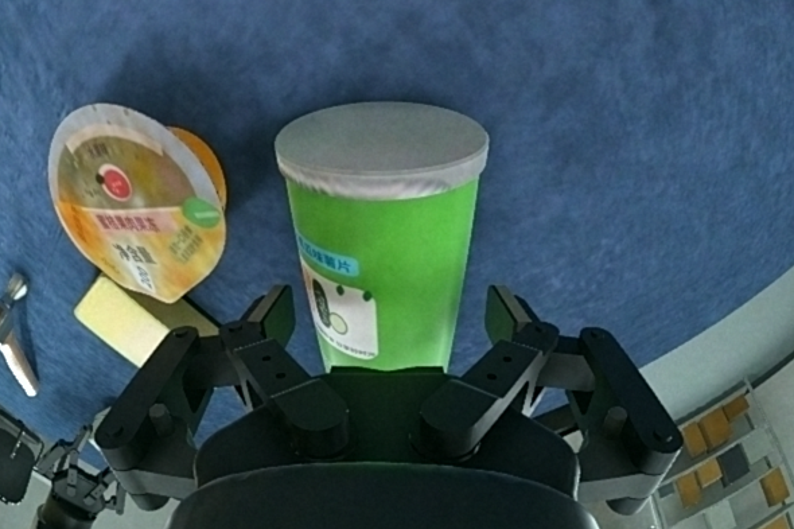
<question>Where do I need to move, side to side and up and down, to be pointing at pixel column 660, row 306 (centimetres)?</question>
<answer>21.0cm right and 4.0cm down</answer>
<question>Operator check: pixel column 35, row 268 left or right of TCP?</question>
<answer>left</answer>
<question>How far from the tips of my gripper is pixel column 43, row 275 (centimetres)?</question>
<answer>28.7cm</answer>
